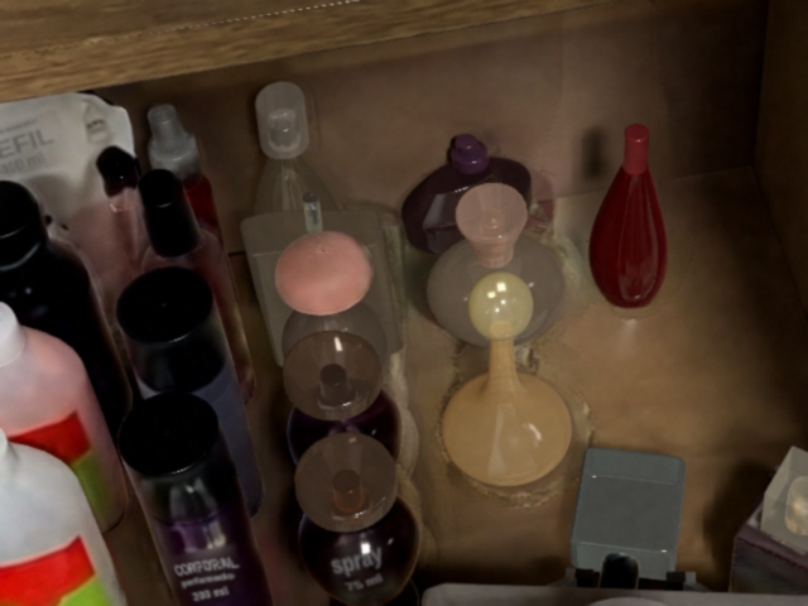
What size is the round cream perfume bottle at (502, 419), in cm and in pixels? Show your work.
Actual size ~ 7.1 cm
Endpoints: (453, 462), (546, 383)
Size in the image = sqrt((546 - 453)**2 + (462 - 383)**2) = 122 px
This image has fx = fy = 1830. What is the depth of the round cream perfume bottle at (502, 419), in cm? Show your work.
Depth = focal length * actual size / size in the image = 1830 * 7.1 / 122 = 106.5 cm
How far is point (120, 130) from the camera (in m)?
1.006
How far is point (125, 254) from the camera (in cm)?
107.8
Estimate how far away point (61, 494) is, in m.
0.891
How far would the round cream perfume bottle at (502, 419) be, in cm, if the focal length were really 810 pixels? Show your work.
Depth = focal length * actual size / size in the image = 810 * 7.1 / 122 = 47.1 cm
